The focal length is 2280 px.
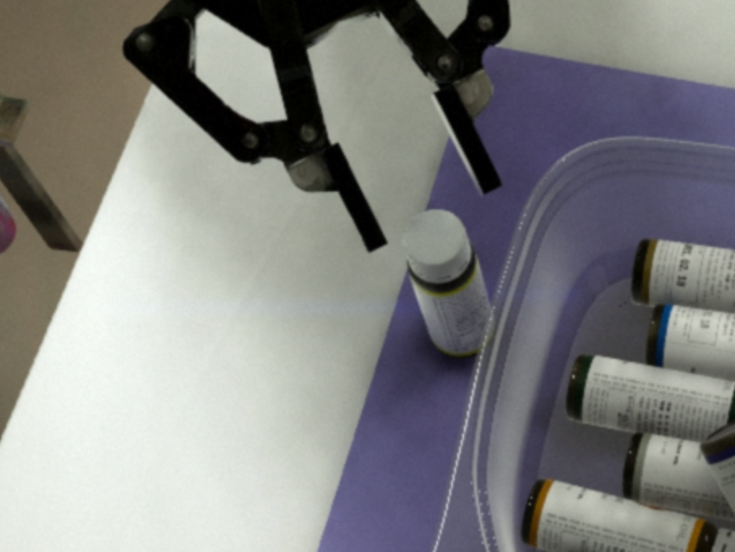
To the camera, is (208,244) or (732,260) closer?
(732,260)

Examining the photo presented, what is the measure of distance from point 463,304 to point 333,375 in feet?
0.237

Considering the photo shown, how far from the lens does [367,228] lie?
29.88 inches

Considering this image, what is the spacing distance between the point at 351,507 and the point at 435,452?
36 mm

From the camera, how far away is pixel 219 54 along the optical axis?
0.894 m

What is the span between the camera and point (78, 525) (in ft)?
2.693

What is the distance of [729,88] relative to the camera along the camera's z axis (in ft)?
2.783

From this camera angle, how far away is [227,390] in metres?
0.833

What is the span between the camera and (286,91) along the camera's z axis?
75.5cm

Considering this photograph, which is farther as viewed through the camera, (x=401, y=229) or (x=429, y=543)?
(x=401, y=229)

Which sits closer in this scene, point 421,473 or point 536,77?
point 421,473

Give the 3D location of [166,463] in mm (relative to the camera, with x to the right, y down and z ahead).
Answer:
(-73, 68, 825)

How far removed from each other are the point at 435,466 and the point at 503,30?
0.158 meters

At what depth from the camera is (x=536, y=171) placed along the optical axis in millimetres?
847

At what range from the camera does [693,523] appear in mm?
756

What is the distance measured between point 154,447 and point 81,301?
6.8 cm

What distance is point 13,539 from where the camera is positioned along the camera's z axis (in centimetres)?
82.2

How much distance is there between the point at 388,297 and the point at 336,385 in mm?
39

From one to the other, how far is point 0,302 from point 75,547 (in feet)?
3.009

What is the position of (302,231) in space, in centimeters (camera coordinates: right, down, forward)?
(-2.4, -1.7, 85.6)

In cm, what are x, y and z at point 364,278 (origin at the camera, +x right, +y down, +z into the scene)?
(-0.1, 0.1, 84.3)
